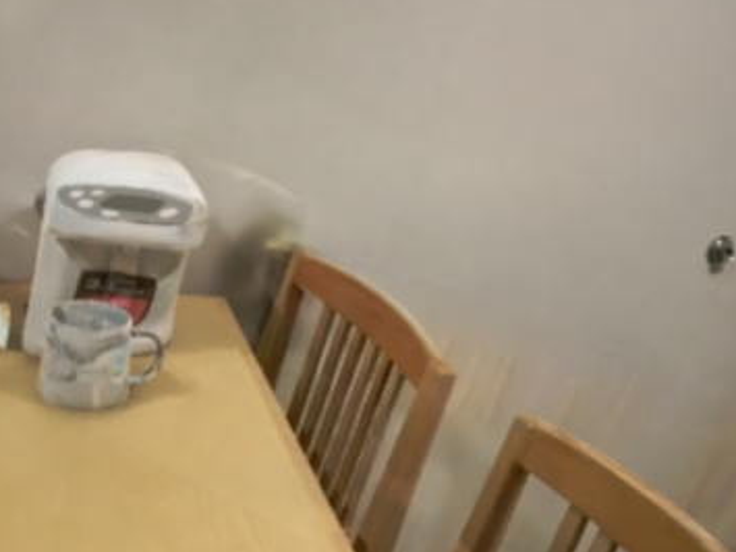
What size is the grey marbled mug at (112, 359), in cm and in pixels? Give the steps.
Physical size: about 13.5 cm
Edge pixels: (44, 350), (161, 366)
Apparent size = sqrt((161 - 44)^2 + (366 - 350)^2) = 118 px
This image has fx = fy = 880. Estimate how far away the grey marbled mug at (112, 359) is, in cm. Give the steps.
Depth = focal length * physical size / apparent size = 880 * 13.5 / 118 = 100.7 cm
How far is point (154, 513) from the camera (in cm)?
85.8
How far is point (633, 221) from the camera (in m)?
1.685
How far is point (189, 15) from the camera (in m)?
1.276
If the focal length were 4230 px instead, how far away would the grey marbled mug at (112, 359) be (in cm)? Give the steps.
Depth = focal length * physical size / apparent size = 4230 * 13.5 / 118 = 483.9 cm
